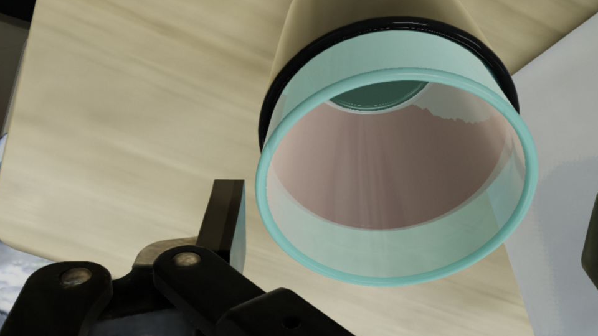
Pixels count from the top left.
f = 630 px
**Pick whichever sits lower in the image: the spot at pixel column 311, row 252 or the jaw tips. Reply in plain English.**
The spot at pixel column 311, row 252 is lower in the image.

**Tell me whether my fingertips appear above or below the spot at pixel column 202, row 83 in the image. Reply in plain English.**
In the image, the fingertips are below the spot at pixel column 202, row 83.

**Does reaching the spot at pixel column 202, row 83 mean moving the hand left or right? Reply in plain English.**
Measured against the claw, the spot at pixel column 202, row 83 lies left.

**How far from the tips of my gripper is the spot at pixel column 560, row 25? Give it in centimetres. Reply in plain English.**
The distance separating the spot at pixel column 560, row 25 from the fingertips is 18.5 centimetres.

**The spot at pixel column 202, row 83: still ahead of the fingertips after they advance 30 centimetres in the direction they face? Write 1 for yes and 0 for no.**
0

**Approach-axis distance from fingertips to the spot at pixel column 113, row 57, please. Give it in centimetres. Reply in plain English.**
Depth-wise, along the approach, the spot at pixel column 113, row 57 lies in front of the fingers by 16.3 centimetres.

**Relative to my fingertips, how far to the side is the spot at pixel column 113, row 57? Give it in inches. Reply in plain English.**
The off-center distance of the spot at pixel column 113, row 57 from the gripper centerline is 4.9 inches to the left.

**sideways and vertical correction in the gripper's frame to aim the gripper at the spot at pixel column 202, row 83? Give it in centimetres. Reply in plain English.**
To center the spot at pixel column 202, row 83 on the tool axis, the gripper moves 8.1 centimetres to the left and 1.3 centimetres down.

